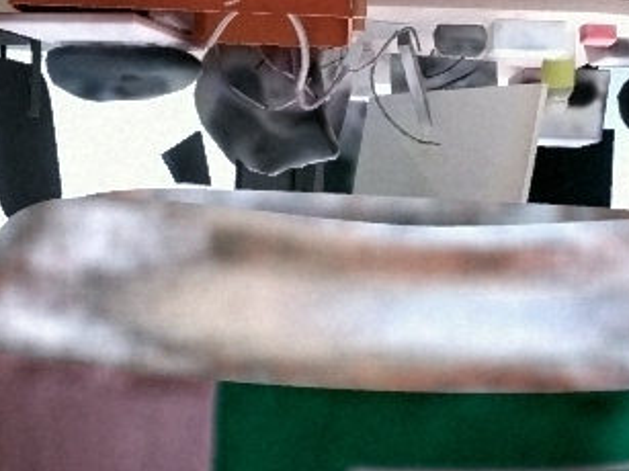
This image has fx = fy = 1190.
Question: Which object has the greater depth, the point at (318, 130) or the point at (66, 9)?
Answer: point at (318, 130)

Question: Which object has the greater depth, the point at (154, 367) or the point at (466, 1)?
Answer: point at (466, 1)

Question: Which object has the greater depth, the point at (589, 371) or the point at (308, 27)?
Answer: point at (308, 27)

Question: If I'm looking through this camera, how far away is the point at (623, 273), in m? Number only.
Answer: 0.05

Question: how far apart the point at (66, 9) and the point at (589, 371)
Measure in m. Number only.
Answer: 1.45

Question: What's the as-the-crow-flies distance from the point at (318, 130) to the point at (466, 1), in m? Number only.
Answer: 0.30

